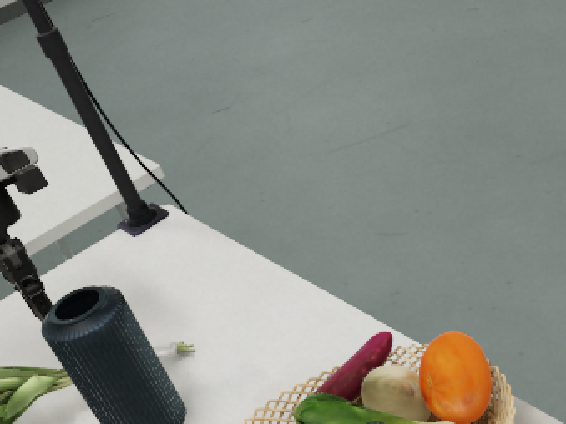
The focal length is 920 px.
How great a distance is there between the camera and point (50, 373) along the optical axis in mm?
1176

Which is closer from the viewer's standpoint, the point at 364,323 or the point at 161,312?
the point at 364,323

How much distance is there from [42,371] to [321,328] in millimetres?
350

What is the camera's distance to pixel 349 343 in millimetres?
1146

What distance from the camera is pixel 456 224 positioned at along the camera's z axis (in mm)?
2668

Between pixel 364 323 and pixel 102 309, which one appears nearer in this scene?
pixel 102 309

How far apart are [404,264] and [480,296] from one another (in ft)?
0.98

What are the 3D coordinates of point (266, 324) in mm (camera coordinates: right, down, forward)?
(-22, 152, 1240)

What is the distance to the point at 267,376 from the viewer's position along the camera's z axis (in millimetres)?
1145

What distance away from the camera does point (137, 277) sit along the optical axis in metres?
1.46

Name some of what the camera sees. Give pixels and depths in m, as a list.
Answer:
- red flowers [2, 404]: 1.115 m
- orange fruit [449, 393]: 0.896 m
- dark ribbed vase [89, 319]: 1.022 m

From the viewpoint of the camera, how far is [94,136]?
4.994ft

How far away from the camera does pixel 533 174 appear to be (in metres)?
2.76

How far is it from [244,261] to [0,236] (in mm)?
388

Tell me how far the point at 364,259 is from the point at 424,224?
0.714 ft

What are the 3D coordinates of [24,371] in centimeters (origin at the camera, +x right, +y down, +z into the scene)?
(-31.4, 19.7, 115.9)

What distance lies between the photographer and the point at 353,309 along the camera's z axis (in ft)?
3.95
